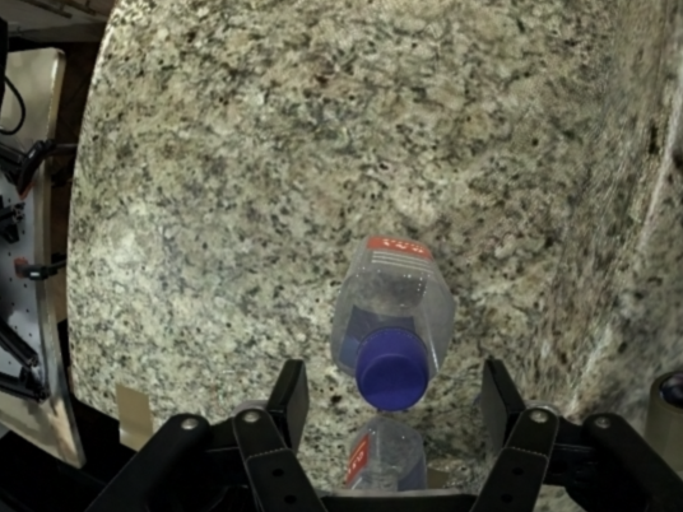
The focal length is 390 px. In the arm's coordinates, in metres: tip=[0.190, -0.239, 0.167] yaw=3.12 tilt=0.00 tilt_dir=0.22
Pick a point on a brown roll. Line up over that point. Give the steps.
Brown roll: at (670, 424)
Where the gripper would land: (391, 272)
Error right in the picture ≈ 0.170 m
Error up in the picture ≈ -0.058 m
Picture right, in the arm's axes = (cos(yaw), sin(yaw)) = (cos(3.12), sin(3.12)) = (-1.000, 0.022)
Picture up, in the arm's axes = (-sin(yaw), cos(yaw)) = (-0.022, -1.000)
Move = error right × picture right + error up × picture up = 0.170 × (-1.000, 0.022) + (-0.058) × (-0.022, -1.000) = (-0.169, 0.062) m
Target = tip + move = (0.190, -0.239) + (-0.169, 0.062) = (0.021, -0.177) m
Distance to move = √((-0.169)² + 0.062²) = 0.180 m
Lined up already (within 0.02 m)? 0.180 ≥ 0.02, so no
